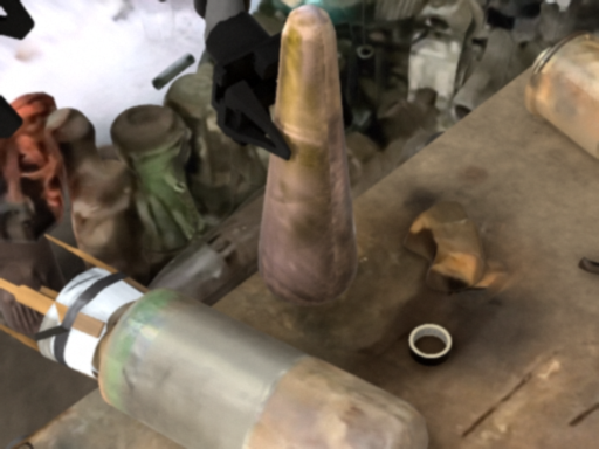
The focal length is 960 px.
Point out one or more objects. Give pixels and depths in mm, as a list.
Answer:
- white cylindrical wrap [63, 324]: 964 mm
- brown tapered cone [291, 268]: 957 mm

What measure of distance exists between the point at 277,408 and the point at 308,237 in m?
0.17

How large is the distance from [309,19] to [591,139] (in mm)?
526

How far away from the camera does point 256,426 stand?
33.47 inches

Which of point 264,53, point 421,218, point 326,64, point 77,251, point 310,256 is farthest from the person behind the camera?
point 421,218

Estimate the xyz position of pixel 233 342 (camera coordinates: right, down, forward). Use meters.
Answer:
(-0.062, 0.111, 0.901)

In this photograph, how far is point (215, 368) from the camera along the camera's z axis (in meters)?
0.88

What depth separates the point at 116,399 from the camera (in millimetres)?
935

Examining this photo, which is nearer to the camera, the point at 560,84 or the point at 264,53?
the point at 264,53

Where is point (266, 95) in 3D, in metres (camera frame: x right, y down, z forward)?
(-0.032, -0.123, 0.912)

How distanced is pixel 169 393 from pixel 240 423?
7.9cm

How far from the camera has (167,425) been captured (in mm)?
905

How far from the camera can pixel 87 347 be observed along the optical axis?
953 millimetres

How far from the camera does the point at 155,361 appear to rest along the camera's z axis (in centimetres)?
90.2

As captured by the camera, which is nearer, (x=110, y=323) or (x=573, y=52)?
(x=110, y=323)

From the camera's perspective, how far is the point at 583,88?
3.857 feet

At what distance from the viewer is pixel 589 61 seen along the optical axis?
118.6 centimetres

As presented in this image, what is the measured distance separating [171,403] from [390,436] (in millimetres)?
210
